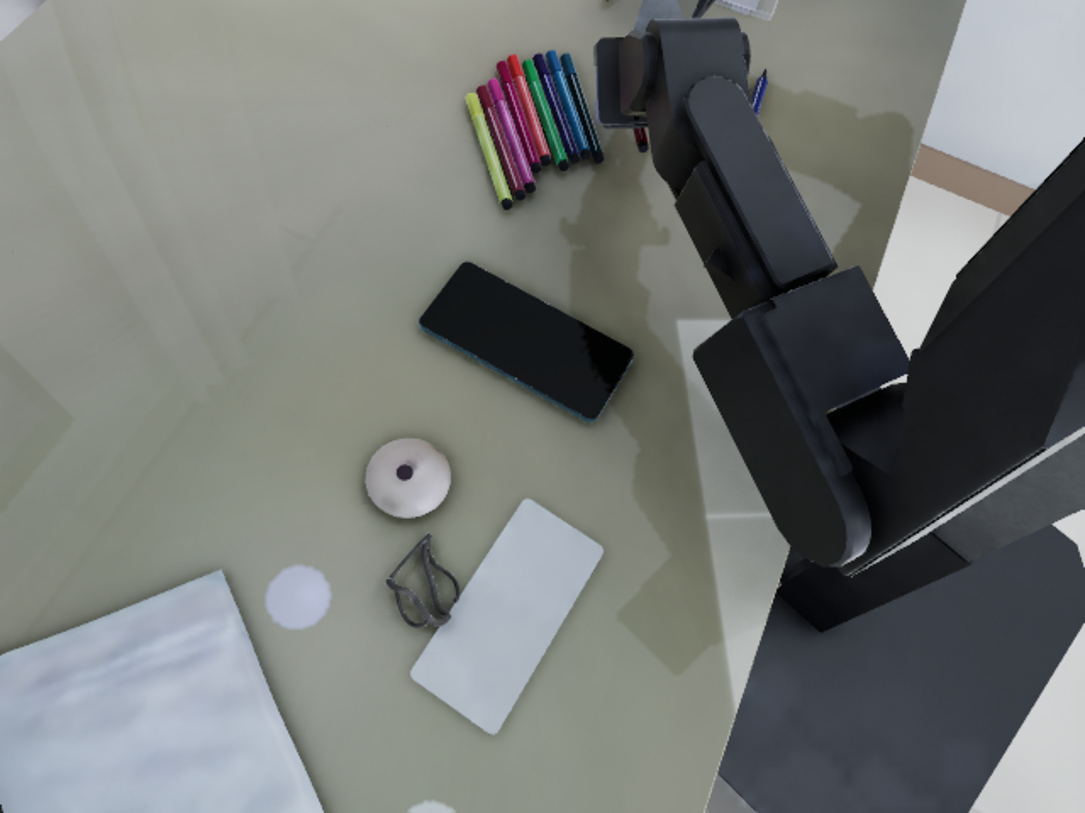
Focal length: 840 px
From where the picture was taken, the light grey rectangular plate is about 58 centimeters away.
Based on the photo, the length of the black smartphone is estimated at 16 centimeters.
The real-world length of the light grey rectangular plate comes to approximately 15 centimeters.
The dark grey accessory lies at roughly 58 centimeters from the camera.
Side to side, the width of the light grey rectangular plate is about 7 centimeters.
